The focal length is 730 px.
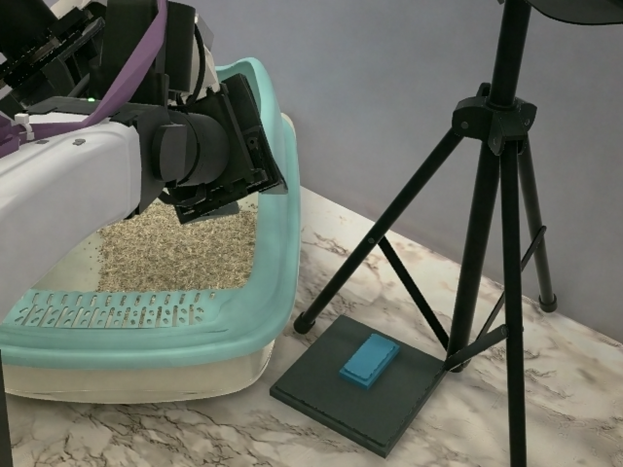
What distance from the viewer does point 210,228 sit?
0.886 meters

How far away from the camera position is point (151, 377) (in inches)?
25.30

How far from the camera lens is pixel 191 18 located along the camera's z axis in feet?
1.640

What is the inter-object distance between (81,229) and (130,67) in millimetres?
104

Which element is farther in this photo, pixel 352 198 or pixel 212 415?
pixel 352 198

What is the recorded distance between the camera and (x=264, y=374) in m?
0.724

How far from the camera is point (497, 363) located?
0.740 m

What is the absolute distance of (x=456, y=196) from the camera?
85.5 cm

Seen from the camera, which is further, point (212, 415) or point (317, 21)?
point (317, 21)

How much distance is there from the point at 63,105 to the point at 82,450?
1.167 ft

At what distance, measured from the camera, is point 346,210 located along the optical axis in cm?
95.9

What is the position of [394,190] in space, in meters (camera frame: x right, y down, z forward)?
(0.105, -0.055, 0.916)

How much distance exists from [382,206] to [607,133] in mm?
319

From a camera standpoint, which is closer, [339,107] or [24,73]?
[24,73]

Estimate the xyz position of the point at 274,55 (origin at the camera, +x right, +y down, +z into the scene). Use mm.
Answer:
(-49, -234, 955)

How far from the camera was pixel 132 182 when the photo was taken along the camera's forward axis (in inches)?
15.73

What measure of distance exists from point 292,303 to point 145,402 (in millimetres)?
164
